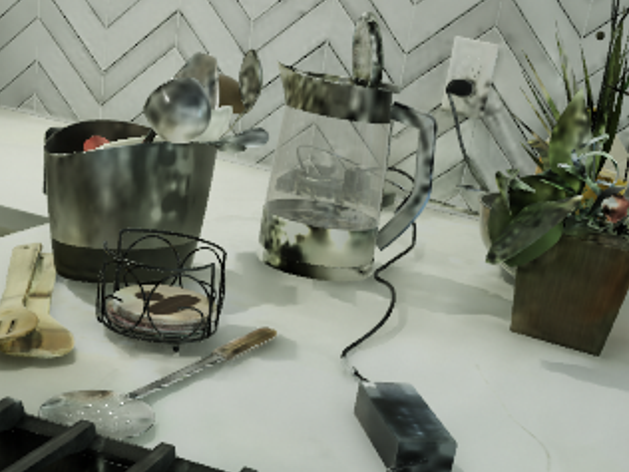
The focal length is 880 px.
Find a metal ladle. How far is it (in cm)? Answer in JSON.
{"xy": [172, 118], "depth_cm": 84.7}
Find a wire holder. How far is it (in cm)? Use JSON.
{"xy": [98, 309], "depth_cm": 83.8}
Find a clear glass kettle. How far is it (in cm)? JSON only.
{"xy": [327, 176], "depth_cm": 107.5}
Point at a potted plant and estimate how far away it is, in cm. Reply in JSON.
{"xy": [550, 249], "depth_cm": 100.9}
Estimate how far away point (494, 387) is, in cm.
89.0
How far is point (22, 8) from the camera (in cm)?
176.4
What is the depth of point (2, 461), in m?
0.616
